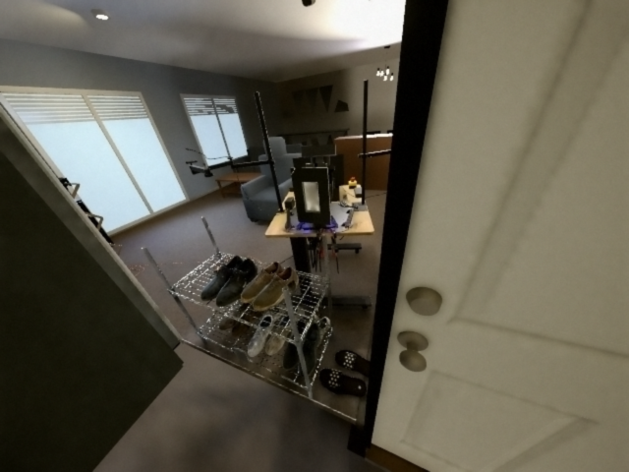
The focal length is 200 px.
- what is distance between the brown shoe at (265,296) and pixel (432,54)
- Approximately 997 mm.
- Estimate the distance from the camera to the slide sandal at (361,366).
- Approximately 1243 mm.
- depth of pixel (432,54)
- Approximately 199 mm.
